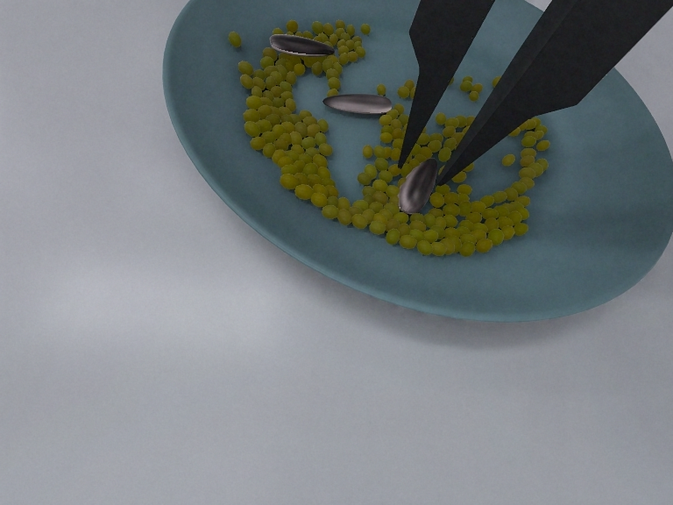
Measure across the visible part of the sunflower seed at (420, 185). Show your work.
True size ~ 1.0 cm
Edges: (406, 177), (431, 192)
Size in the image = sqrt((431 - 406)**2 + (192 - 177)**2) = 29 px
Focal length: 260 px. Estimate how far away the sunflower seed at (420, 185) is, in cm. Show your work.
Depth = focal length * true size / size in the image = 260 * 1.0 / 29 = 9.0 cm
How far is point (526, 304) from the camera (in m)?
0.063
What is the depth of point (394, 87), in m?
0.117
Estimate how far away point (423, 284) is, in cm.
6.4
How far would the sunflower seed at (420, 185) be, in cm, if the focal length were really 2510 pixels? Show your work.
Depth = focal length * true size / size in the image = 2510 * 1.0 / 29 = 86.6 cm
